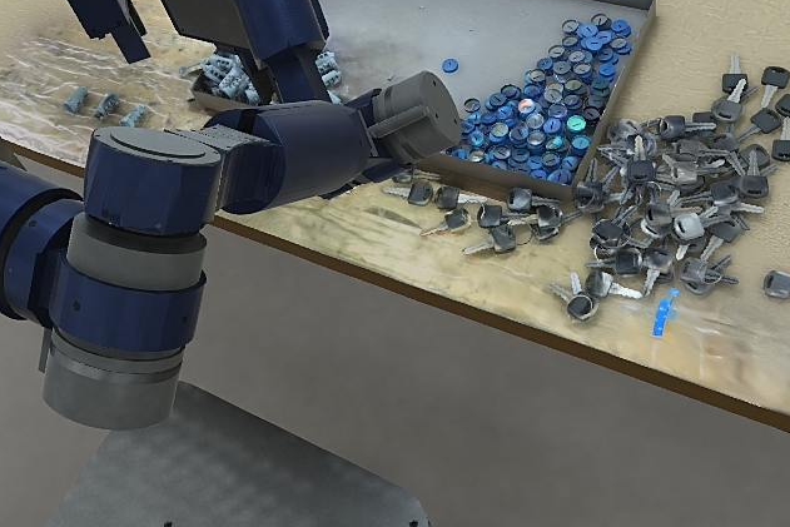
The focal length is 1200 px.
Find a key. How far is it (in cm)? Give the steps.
Pixel: (689, 223)
Edges: (674, 229), (731, 215)
Size in pixels = √((731 − 674)² + (229 − 215)²) = 59 px
Actual size ≈ 5.5 cm
Distance = focal length × actual size ÷ size in pixels = 1200 × 5.5 ÷ 59 = 111.9 cm
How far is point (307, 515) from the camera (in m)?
1.640
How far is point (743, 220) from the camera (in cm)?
112.8
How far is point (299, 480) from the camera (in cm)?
167.3
